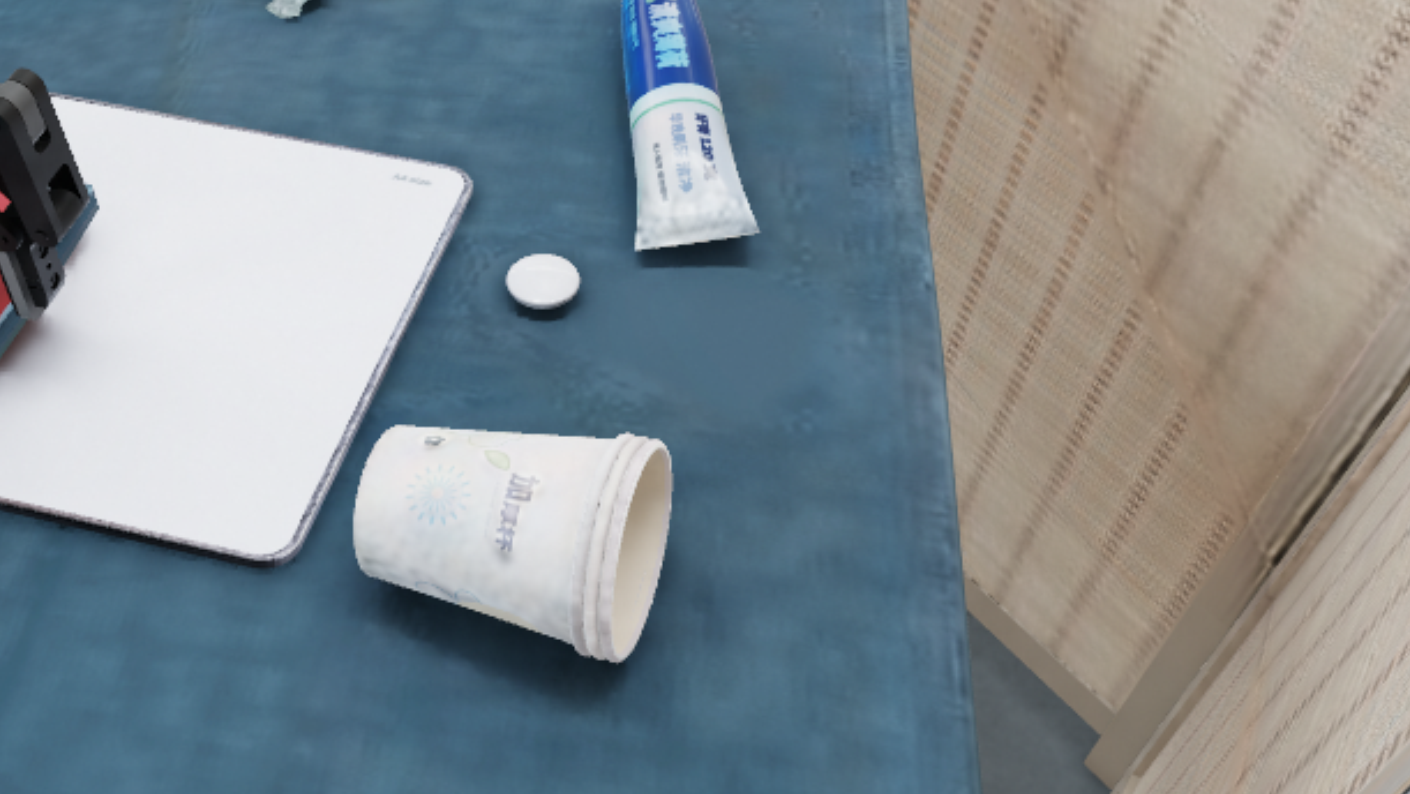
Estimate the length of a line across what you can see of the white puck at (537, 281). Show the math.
Real size ≈ 3.0 cm
Edges: (505, 281), (578, 281)
Apparent size = 578 - 505 = 73 px
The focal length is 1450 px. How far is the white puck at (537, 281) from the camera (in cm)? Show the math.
Depth = focal length × real size / apparent size = 1450 × 3.0 / 73 = 59.6 cm
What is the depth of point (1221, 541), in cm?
103.7
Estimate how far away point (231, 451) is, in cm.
53.3
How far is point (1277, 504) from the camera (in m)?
0.976
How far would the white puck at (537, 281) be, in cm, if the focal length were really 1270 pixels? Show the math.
Depth = focal length × real size / apparent size = 1270 × 3.0 / 73 = 52.2 cm
